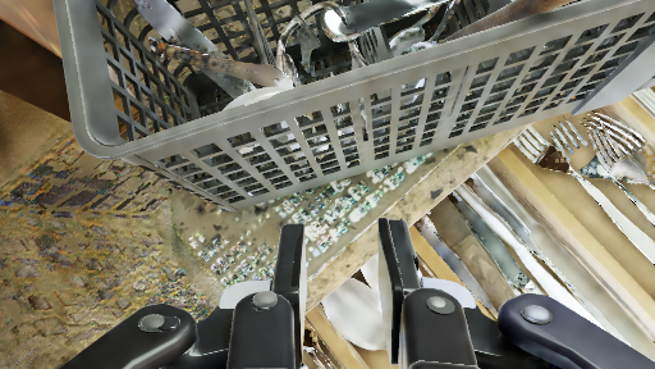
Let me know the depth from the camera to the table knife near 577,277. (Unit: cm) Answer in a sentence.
Its depth is about 38.7cm.
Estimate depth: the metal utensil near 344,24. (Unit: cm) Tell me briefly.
Approximately 21.2cm.
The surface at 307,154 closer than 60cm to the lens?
Yep.
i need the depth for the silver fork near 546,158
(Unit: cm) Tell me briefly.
Maybe 41.0cm.
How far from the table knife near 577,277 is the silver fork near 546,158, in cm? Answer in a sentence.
I'd say 9.4cm.
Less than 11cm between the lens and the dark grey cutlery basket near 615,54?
Nope.
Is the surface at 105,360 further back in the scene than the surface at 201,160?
Nope.
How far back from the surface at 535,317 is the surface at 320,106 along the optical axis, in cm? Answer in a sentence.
My estimate is 9.5cm.
